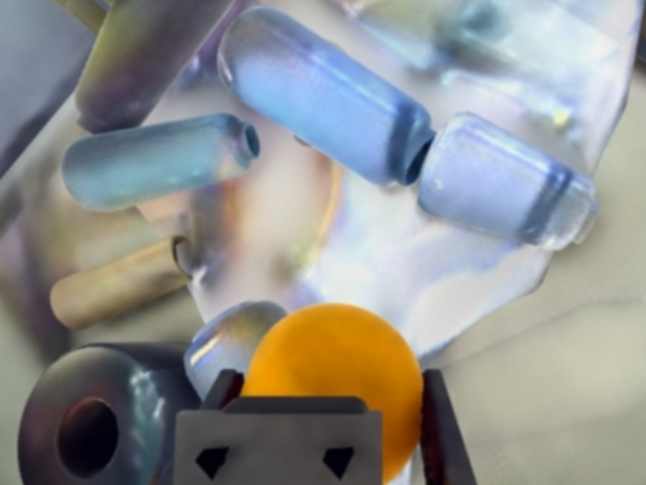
Which is closer to the camera if you compare the teal blue cylinder at (115, 160) and the pale blue tapered cylinder at (471, 157)?
the pale blue tapered cylinder
For the cardboard core at (149, 271) and point (571, 268), how much farther from the camera is the first, in cm?
approximately 5.3 centimetres
Estimate how far from the lens point (616, 461) is. (in cm)
approximately 19.6 centimetres
How far away from the viewer does point (49, 351) sit, in cm?
approximately 32.5 centimetres
